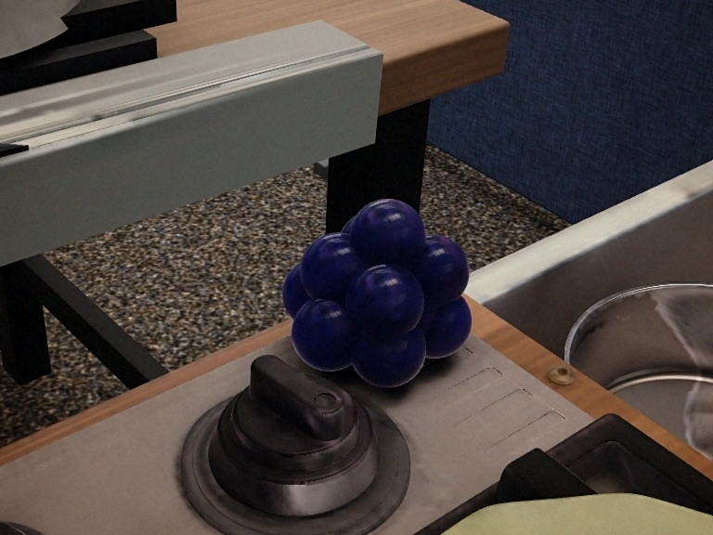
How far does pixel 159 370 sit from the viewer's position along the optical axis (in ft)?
2.79

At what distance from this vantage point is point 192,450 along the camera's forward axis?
23.4 cm

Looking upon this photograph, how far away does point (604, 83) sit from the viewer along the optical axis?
1199 millimetres

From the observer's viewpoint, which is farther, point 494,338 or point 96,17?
point 96,17

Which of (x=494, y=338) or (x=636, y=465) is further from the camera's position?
(x=494, y=338)

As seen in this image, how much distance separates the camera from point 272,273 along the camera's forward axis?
1.25 m

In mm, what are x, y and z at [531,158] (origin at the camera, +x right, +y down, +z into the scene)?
(211, -132, 1323)

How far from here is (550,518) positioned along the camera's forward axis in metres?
0.19

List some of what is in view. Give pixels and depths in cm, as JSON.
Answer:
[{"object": "blue fruit", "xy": [387, 276], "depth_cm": 24.3}, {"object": "knob", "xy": [288, 450], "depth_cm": 21.7}]

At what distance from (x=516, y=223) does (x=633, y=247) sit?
3.275 ft

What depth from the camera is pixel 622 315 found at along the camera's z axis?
0.34 meters

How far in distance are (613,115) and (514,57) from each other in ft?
0.50

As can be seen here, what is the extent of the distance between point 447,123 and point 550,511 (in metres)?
1.25

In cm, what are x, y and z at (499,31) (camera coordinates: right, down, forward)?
(6.3, -10.5, 48.7)

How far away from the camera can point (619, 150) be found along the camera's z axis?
1.21 m

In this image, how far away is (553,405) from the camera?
0.25 m

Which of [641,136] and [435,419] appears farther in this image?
[641,136]

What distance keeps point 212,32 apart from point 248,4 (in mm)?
37
